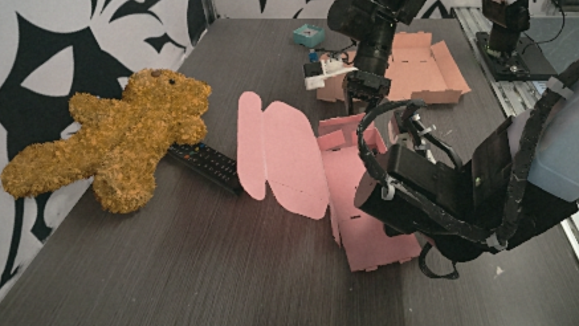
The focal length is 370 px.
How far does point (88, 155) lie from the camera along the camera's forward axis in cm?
62.4

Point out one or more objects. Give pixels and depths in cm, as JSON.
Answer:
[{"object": "black remote control", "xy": [219, 171], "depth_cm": 60.7}, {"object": "brown teddy bear", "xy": [133, 145], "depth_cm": 61.7}]

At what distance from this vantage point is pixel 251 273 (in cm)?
50.2

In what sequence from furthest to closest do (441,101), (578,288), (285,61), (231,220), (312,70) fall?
1. (285,61)
2. (441,101)
3. (312,70)
4. (231,220)
5. (578,288)

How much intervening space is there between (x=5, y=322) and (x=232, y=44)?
69.7 centimetres

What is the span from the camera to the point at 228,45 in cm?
96.5

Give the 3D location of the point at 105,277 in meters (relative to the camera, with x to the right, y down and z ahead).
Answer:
(-0.222, 0.138, 0.529)

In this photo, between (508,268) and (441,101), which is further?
(441,101)

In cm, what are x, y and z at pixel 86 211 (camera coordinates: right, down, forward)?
(-28.9, 6.4, 61.4)

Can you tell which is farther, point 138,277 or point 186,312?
point 138,277

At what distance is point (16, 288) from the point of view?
0.537 m

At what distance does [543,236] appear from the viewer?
472 mm

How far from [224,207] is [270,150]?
0.419 ft

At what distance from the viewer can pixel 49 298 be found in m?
0.519

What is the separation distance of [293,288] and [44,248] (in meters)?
0.347

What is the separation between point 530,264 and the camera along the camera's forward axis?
0.450m

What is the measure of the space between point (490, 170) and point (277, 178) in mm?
265

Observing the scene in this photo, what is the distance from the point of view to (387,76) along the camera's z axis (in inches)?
30.96
